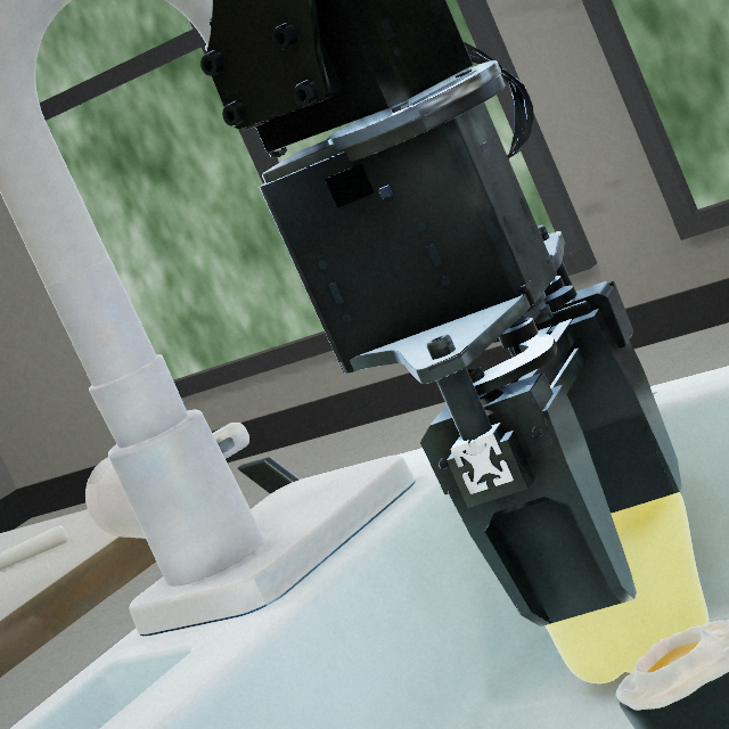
<question>How far does the point at [32, 601] lie from the point of view of this shot? Round it.</question>
<answer>64 centimeters.</answer>
<question>If you measured straight from the point at [545, 431] to the point at [578, 646] with a ruler, what would you get? Round it.</question>
<answer>13 centimeters.</answer>
<question>the depth at the point at [35, 719]? Round it.</question>
<answer>48 centimeters.</answer>
<question>Taking the point at [545, 431] as the closer one, how much farther is the point at [329, 606]? Round it.</question>
<answer>11 centimeters.</answer>
